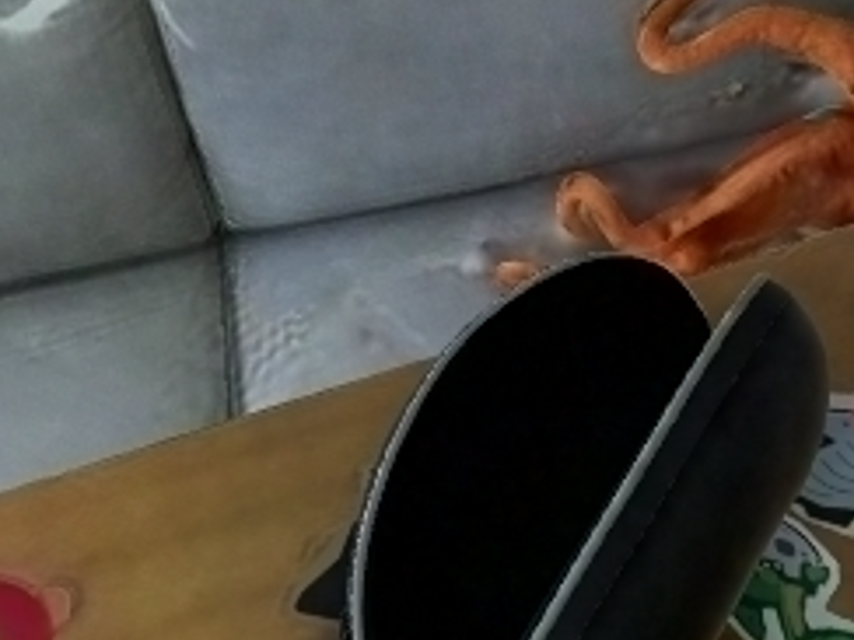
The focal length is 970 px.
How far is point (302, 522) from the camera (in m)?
0.302
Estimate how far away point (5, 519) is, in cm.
31.5
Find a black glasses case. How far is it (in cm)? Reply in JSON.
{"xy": [481, 554], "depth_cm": 28.1}
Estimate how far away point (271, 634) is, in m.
0.276
